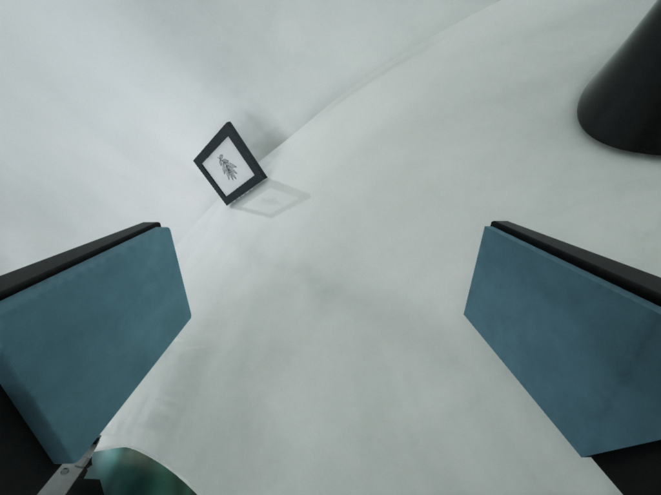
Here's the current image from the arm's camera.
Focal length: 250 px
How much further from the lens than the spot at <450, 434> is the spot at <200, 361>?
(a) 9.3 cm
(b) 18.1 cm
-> b
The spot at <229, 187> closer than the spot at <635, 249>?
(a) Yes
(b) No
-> b
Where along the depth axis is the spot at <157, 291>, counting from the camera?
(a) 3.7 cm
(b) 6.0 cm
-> b
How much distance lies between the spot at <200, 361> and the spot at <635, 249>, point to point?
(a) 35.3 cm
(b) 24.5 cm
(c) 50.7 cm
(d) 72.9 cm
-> a
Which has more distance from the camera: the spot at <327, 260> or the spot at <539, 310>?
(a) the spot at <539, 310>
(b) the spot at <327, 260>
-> b
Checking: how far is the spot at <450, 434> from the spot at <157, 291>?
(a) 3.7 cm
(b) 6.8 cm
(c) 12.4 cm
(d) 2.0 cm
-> c
